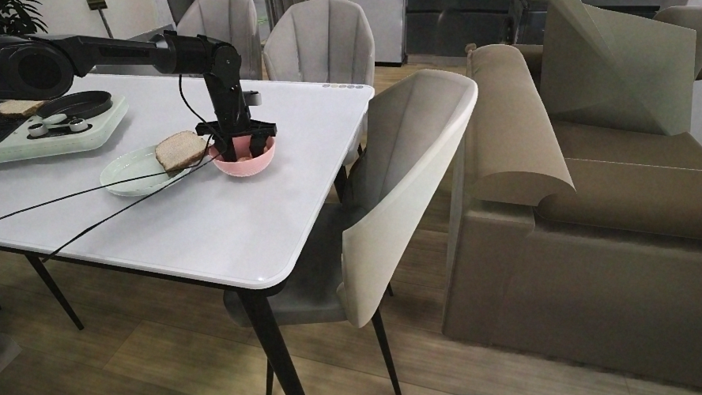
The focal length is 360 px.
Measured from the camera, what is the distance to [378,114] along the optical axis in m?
0.907

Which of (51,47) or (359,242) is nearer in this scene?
(51,47)

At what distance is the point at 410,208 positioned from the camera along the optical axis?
0.612 metres

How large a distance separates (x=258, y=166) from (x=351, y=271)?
0.271 m

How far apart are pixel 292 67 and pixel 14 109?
0.945 meters

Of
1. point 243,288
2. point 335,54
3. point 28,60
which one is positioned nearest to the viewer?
point 28,60

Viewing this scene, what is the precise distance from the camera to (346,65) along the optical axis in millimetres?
1530

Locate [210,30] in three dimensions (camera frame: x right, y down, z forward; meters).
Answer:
(-0.743, -0.889, 1.879)

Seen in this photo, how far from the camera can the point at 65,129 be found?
0.832 meters

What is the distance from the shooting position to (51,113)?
0.920 metres

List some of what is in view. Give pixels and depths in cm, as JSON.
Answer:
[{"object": "dining chair", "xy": [327, 281], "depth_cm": 85.1}, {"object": "round frying pan", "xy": [61, 110], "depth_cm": 94.1}, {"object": "pink bowl", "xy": [260, 165], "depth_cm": 70.3}, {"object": "furniture", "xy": [62, 300], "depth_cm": 127.8}]

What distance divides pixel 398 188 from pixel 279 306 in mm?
427

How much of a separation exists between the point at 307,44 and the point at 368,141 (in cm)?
81.5

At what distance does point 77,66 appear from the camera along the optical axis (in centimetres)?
41.6

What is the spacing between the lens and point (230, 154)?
724 millimetres

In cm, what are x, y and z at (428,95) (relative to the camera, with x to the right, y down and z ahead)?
(17.2, -22.5, 77.4)

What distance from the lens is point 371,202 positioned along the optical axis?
3.340 ft

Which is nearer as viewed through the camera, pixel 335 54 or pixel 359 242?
pixel 359 242
